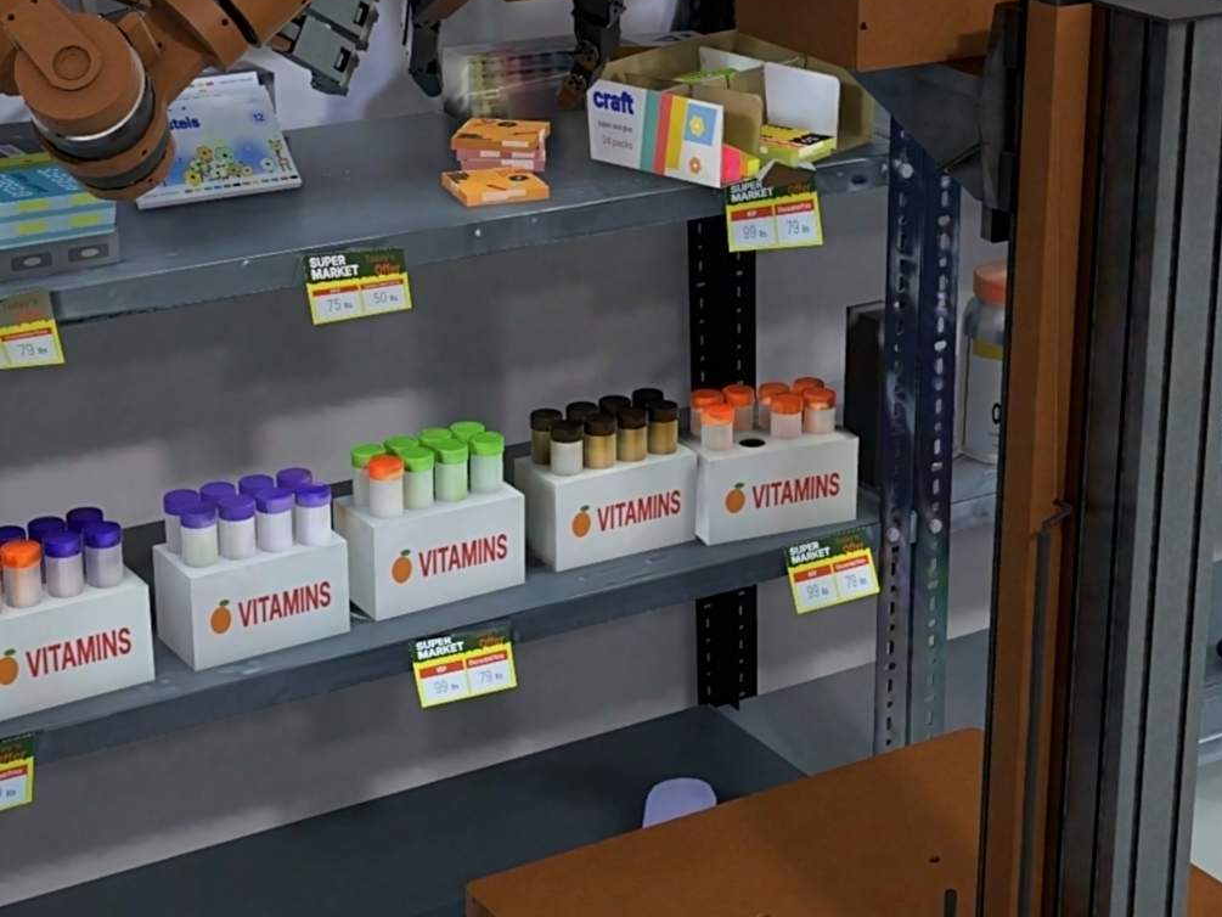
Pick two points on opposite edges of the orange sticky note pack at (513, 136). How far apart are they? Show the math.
True size: about 8.5 cm
Edges: (457, 133), (545, 138)
Apparent size = sqrt((545 - 457)^2 + (138 - 133)^2) = 88 px
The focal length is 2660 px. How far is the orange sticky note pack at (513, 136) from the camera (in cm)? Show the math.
Depth = focal length * true size / apparent size = 2660 * 8.5 / 88 = 256.9 cm
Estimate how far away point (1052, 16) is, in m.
1.848
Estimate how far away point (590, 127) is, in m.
2.568
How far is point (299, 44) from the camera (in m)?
1.963
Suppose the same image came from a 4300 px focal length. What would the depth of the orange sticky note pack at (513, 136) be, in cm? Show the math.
Depth = focal length * true size / apparent size = 4300 * 8.5 / 88 = 415.3 cm
